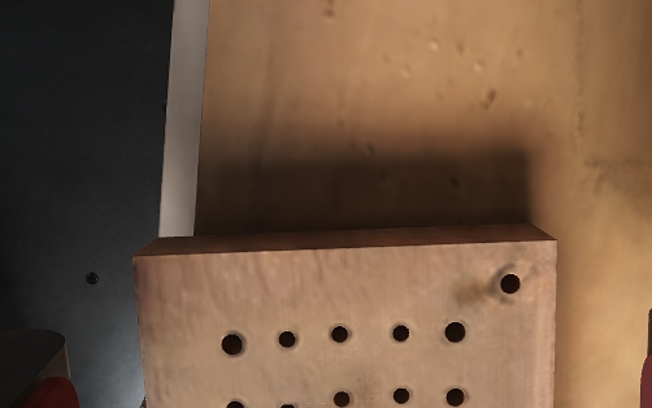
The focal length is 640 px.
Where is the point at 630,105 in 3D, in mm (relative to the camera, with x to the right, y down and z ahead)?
(69, -22, 145)

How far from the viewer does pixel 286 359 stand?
136mm

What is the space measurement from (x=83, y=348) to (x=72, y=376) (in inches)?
1.28

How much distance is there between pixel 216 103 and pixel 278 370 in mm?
61

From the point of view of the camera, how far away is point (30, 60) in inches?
24.11

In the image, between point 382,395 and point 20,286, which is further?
point 20,286

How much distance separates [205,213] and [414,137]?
0.169 feet

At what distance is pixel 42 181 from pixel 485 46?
57.6 centimetres

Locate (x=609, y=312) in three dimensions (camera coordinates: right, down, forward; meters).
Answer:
(0.068, 0.026, 0.153)

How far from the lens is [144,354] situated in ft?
0.449

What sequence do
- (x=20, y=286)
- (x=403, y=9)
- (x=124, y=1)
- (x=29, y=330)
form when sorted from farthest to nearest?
(x=20, y=286) > (x=124, y=1) > (x=403, y=9) > (x=29, y=330)

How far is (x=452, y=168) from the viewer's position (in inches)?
5.84

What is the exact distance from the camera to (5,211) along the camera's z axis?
2.085 ft

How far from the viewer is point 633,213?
149 millimetres

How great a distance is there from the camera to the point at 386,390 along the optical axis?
0.137m

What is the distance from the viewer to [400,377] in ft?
0.447

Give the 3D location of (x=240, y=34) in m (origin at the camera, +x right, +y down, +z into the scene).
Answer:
(-0.019, -0.038, 0.145)

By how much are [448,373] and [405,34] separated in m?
0.075

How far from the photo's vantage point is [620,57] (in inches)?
5.65

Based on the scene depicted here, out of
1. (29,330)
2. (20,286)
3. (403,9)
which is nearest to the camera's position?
(29,330)

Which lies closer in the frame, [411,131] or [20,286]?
[411,131]

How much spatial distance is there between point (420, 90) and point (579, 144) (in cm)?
3.9
